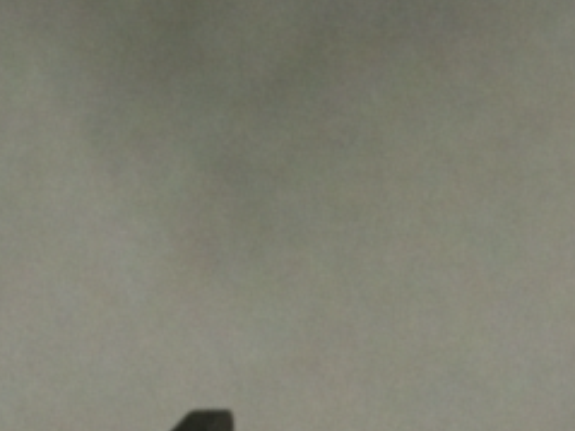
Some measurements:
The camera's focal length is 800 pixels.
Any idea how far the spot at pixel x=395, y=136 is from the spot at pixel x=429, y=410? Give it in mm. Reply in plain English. The distance of the spot at pixel x=395, y=136 from the spot at pixel x=429, y=410 is about 70 mm.
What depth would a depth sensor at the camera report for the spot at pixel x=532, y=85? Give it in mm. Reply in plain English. The camera sees the spot at pixel x=532, y=85 at a depth of 181 mm.
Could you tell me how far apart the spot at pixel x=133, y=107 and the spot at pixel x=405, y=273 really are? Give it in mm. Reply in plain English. Going straight from the spot at pixel x=133, y=107 to the spot at pixel x=405, y=273 covers 77 mm.
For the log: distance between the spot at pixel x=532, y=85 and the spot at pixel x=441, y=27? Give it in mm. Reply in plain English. The segment joining the spot at pixel x=532, y=85 and the spot at pixel x=441, y=27 has a length of 25 mm.
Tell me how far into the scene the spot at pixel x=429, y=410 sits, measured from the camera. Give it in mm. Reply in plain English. The z-distance from the camera to the spot at pixel x=429, y=410 is 198 mm.
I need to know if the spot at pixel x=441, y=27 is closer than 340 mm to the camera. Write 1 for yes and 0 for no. 1
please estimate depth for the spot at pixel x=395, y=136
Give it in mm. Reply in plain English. The z-distance from the camera to the spot at pixel x=395, y=136 is 190 mm.
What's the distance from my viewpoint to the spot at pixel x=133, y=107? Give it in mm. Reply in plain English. From where the picture was taken, the spot at pixel x=133, y=107 is about 205 mm away.
